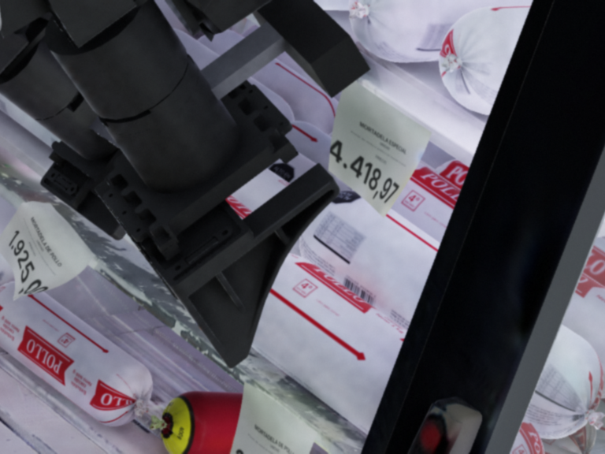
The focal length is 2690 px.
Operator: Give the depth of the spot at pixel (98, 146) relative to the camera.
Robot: Around 189 cm
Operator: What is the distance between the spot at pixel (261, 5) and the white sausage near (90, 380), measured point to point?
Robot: Around 97 cm
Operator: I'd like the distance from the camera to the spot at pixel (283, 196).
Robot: Around 138 cm
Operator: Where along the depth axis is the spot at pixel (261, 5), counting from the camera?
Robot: Around 135 cm
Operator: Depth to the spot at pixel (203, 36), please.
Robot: Around 238 cm
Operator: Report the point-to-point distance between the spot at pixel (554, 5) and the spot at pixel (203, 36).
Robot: Around 85 cm
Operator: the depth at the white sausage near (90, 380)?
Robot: Around 228 cm
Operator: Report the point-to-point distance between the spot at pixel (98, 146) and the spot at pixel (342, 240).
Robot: Around 19 cm
